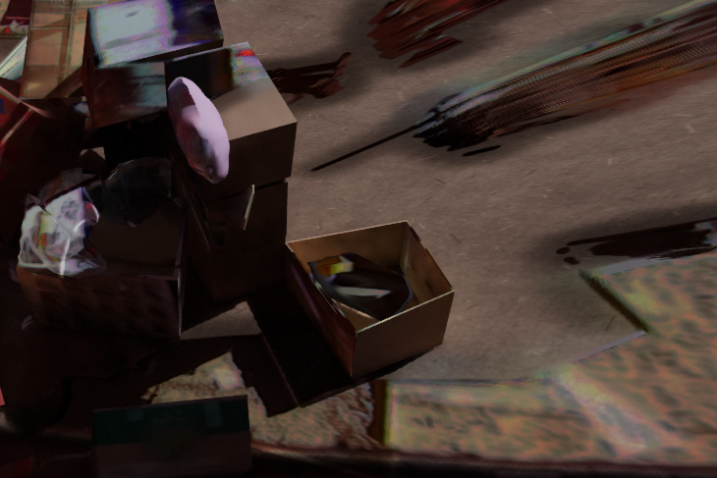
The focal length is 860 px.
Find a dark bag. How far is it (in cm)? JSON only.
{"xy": [133, 188], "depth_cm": 276.9}
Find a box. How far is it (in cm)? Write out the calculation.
Position in the image: (130, 42)
Opposite edges: (81, 71), (222, 35)
Span in pixels = √((222 − 81)² + (71 − 35)²) = 146 px
Actual span ≈ 47.7 cm
Distance = focal length × actual span / span in pixels = 860 × 47.7 / 146 = 281.0 cm
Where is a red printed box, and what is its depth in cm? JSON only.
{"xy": [31, 136], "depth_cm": 280.7}
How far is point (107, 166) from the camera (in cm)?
302.8
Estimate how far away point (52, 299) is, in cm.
266.6
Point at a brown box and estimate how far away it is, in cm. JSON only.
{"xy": [254, 125], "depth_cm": 246.1}
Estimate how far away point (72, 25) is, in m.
2.914
